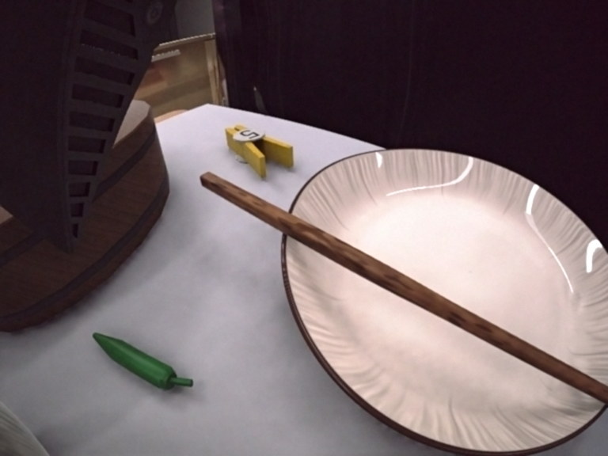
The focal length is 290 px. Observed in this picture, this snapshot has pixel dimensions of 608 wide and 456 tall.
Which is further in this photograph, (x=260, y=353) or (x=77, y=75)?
(x=260, y=353)

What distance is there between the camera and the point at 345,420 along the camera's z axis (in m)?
0.09

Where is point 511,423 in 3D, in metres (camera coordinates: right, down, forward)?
(0.070, 0.065, 0.063)

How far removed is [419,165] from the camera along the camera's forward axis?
178 millimetres

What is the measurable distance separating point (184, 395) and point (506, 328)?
0.14 m

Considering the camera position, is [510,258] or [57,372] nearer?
[57,372]

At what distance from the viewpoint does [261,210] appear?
11.3 cm

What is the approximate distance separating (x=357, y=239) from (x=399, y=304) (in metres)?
0.04

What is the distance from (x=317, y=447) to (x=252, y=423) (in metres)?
0.02

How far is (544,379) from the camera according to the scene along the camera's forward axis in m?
0.08

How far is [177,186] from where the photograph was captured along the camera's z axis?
203mm

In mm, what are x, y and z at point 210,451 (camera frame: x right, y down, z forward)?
(-32, 77, 75)

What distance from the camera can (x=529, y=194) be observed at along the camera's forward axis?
150 mm

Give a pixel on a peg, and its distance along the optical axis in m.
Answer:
(259, 146), 0.225 m

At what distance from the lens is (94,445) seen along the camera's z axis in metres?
0.07

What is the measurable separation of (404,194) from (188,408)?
0.537 feet

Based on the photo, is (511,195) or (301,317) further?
(511,195)

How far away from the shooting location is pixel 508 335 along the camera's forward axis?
67mm

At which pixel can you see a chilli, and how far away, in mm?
[115, 348], 93 mm
